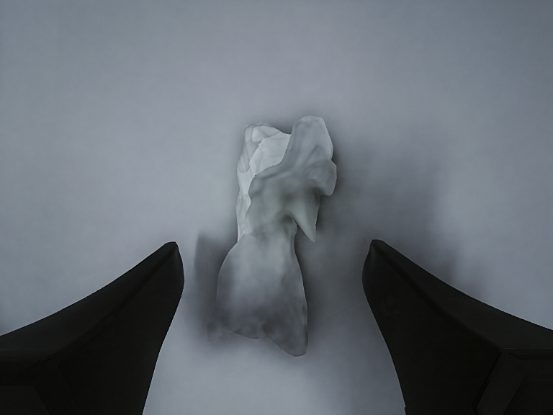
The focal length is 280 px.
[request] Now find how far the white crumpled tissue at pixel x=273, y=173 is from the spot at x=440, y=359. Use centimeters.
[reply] 7.6 cm
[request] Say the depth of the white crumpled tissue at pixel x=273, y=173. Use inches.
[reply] 4.3 in
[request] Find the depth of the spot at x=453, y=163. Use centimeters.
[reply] 14.0 cm
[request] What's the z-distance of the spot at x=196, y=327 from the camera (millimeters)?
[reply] 146 mm
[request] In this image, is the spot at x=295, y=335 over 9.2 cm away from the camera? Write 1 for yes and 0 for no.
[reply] 1
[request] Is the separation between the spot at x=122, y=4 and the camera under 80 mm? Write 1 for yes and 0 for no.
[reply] 0
